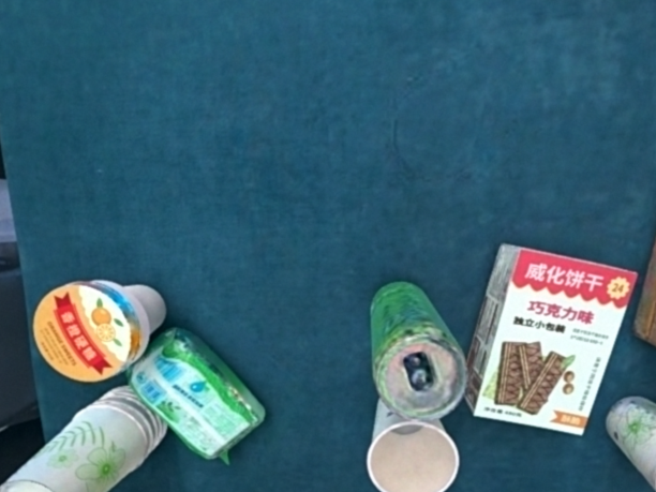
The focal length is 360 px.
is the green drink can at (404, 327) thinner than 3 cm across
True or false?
False

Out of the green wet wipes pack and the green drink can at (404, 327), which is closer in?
The green drink can

